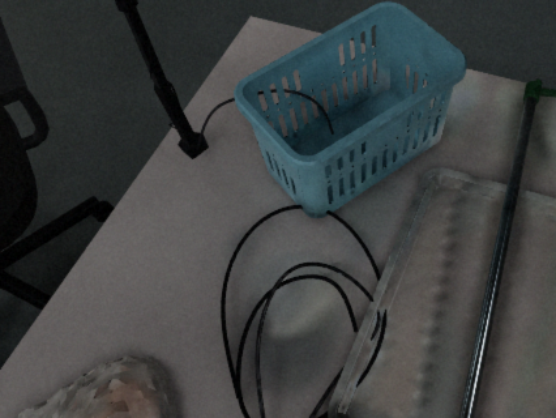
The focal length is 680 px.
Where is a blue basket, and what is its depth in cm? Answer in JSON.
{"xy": [306, 157], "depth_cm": 81.8}
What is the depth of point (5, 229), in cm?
128.0
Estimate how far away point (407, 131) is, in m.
0.930
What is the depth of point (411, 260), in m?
0.908
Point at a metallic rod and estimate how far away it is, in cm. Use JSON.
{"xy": [467, 397], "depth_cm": 77.2}
